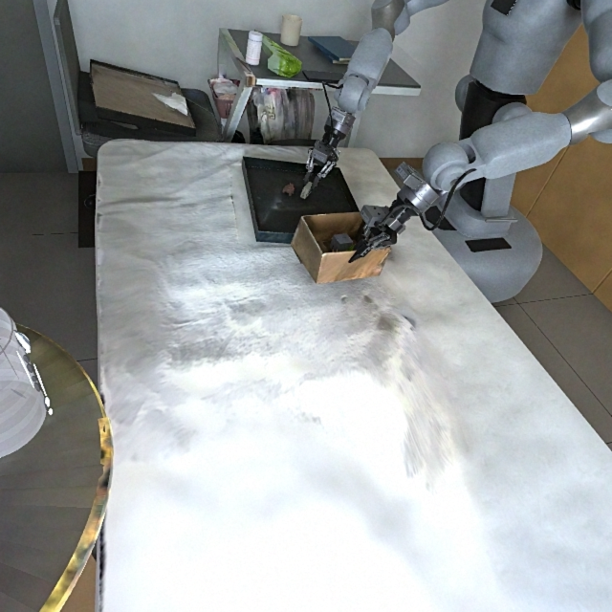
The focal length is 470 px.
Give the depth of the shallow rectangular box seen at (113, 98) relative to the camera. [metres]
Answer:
1.64 metres
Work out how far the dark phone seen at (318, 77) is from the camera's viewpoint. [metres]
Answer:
1.61 metres
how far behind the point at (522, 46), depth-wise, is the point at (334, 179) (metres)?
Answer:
0.36 metres
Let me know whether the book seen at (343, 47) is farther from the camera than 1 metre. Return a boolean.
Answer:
True
